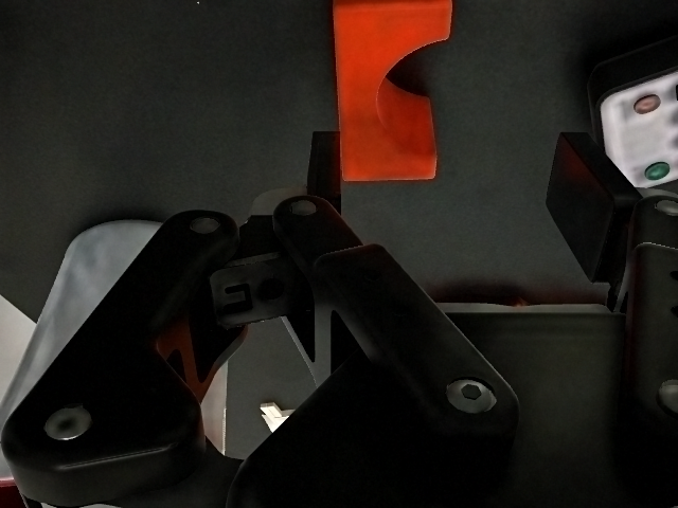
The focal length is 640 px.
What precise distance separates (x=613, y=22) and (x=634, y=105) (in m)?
0.026

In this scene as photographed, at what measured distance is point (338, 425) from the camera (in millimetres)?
80

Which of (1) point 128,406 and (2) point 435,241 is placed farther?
(2) point 435,241

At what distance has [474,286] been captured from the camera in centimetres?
29.8

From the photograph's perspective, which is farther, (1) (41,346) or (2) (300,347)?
(1) (41,346)

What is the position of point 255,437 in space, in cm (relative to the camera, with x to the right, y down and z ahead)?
(-5.7, 12.7, 44.0)

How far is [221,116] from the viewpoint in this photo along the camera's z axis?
0.722 ft

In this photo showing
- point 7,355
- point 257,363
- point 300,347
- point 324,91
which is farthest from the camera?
point 7,355

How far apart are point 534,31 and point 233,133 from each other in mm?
105

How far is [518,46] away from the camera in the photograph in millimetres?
197

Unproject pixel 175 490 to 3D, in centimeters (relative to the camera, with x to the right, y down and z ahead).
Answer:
(-2.1, 3.0, 8.0)

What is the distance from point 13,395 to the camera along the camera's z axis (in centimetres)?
21.4

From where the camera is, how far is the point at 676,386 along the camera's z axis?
0.077m

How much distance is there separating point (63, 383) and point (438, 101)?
163mm

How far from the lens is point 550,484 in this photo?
7.3cm

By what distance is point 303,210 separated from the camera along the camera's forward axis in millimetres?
119

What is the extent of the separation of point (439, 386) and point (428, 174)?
13.0 centimetres
